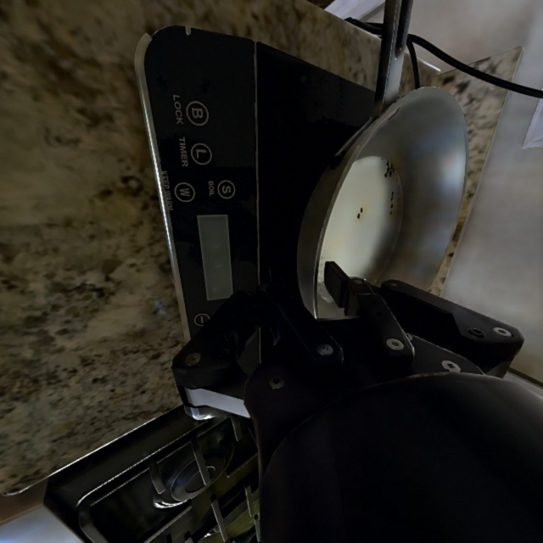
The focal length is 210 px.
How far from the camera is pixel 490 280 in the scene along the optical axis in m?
0.362

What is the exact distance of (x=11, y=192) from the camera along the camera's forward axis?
5.41 inches

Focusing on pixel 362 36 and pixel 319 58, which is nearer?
pixel 319 58

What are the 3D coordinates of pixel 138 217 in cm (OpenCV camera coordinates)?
(-11.6, -4.7, 18.0)

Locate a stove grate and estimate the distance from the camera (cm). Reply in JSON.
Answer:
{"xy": [99, 533], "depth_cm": 23.4}

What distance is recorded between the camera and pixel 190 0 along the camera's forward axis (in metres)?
0.155

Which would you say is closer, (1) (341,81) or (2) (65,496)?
(1) (341,81)

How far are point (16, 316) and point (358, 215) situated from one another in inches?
12.70

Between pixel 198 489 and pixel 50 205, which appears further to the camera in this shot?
pixel 198 489

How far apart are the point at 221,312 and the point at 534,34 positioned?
0.517 metres

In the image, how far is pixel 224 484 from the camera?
419mm

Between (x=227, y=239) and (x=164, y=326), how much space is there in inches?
5.02

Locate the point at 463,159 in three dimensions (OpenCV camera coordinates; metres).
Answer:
(0.220, -0.128, 0.237)

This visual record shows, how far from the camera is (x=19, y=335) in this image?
162mm

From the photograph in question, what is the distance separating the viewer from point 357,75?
0.847 feet

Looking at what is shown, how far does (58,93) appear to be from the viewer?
0.135 meters

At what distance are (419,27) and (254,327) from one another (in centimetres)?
57.3

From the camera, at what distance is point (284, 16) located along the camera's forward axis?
193mm
